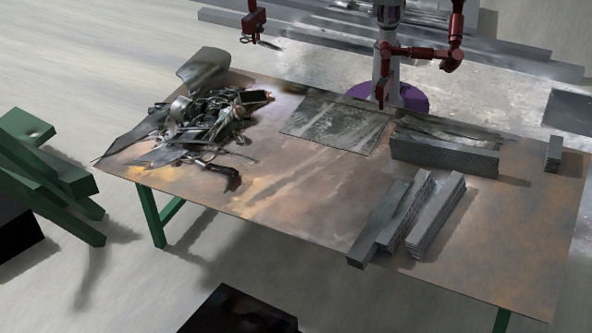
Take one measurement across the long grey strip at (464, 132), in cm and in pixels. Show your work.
Physical span ≈ 34.5 cm
Edges: (432, 126), (503, 141)
Apparent span = √((503 - 432)² + (141 - 126)²) = 73 px
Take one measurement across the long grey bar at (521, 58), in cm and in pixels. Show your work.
Physical span ≈ 20.4 cm
Edges: (519, 72), (525, 45)
Apparent span = √((525 - 519)² + (72 - 45)²) = 28 px
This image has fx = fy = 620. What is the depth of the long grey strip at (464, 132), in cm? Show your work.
Depth = focal length · physical span / apparent span = 620 · 34.5 / 73 = 293.0 cm
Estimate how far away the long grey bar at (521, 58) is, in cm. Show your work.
Depth = focal length · physical span / apparent span = 620 · 20.4 / 28 = 451.7 cm
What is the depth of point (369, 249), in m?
2.390
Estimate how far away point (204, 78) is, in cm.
331.6
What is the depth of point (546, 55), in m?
4.450
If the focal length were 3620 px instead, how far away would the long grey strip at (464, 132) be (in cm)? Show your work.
Depth = focal length · physical span / apparent span = 3620 · 34.5 / 73 = 1710.8 cm
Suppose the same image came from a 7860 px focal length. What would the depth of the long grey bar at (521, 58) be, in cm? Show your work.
Depth = focal length · physical span / apparent span = 7860 · 20.4 / 28 = 5726.6 cm
